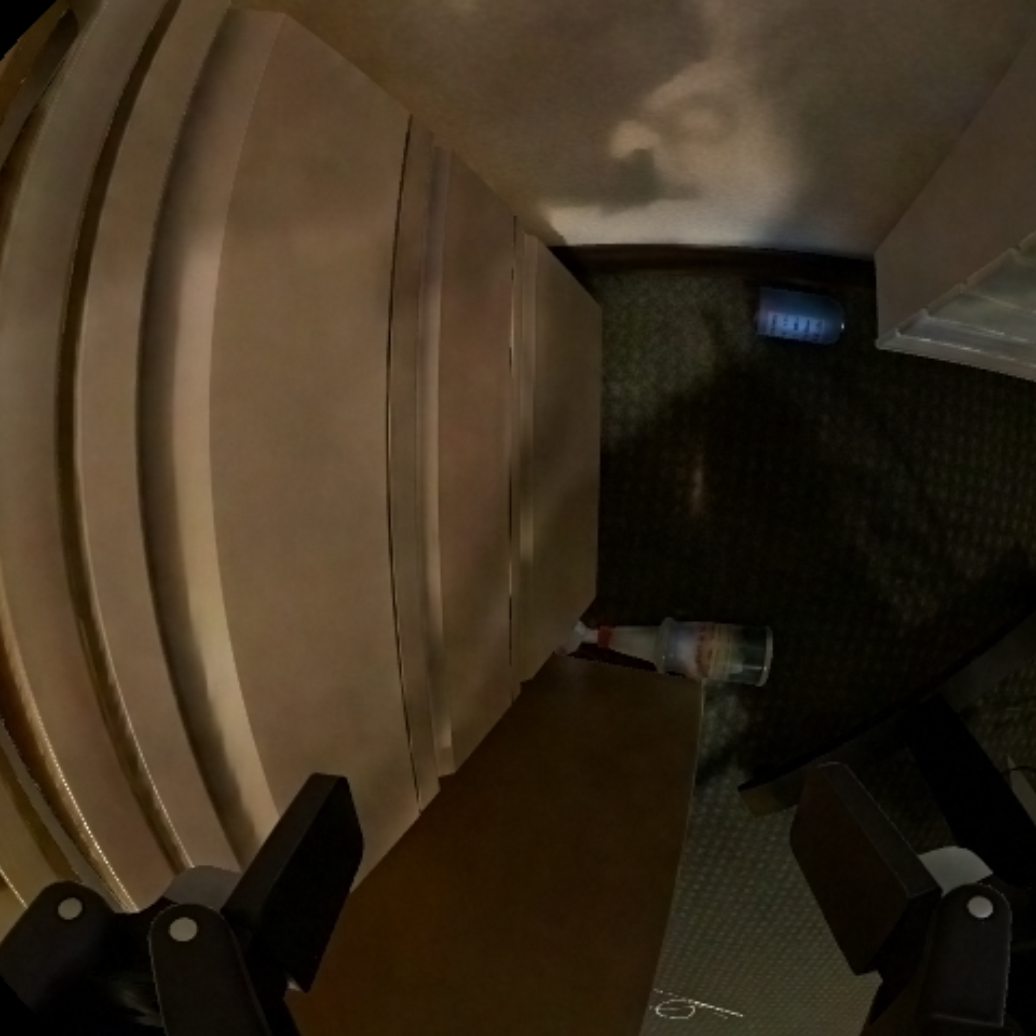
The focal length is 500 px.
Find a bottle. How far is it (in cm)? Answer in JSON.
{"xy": [750, 661], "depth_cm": 61.6}
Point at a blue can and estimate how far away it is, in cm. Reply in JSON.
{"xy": [803, 309], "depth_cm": 54.2}
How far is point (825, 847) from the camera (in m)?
0.065
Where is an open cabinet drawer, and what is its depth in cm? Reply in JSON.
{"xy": [9, 573], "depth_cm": 6.4}
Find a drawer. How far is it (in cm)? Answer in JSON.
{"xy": [430, 465], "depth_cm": 25.8}
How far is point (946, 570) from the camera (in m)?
0.581
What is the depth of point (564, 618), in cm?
52.1
